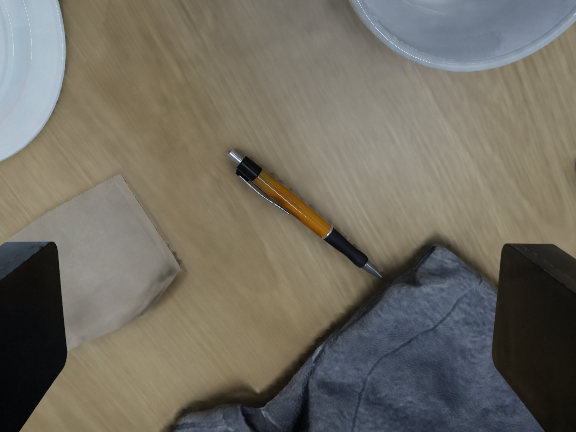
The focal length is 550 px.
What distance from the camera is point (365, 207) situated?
37.7cm

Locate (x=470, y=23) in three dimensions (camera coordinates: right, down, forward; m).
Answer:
(0.102, -0.108, 0.309)

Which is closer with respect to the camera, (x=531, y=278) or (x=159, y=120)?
(x=531, y=278)

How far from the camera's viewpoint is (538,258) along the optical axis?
0.080m

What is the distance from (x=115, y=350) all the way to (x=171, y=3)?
0.264 metres

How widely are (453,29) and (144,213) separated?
0.758 feet

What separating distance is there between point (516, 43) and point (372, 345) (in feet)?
0.718

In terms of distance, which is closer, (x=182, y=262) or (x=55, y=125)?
(x=55, y=125)

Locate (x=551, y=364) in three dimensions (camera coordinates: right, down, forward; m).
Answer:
(0.035, 0.020, 0.073)

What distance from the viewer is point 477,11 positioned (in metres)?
0.311

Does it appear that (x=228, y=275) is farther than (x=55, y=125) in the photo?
Yes

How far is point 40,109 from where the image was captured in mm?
354

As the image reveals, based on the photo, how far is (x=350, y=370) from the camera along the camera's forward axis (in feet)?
1.309

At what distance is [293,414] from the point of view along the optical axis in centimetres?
41.0

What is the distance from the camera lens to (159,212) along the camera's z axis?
0.384 m

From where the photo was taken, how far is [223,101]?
0.353 m

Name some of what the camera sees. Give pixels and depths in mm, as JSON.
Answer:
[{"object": "orange pen", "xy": [289, 198], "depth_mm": 364}]

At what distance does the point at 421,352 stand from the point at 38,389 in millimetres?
330
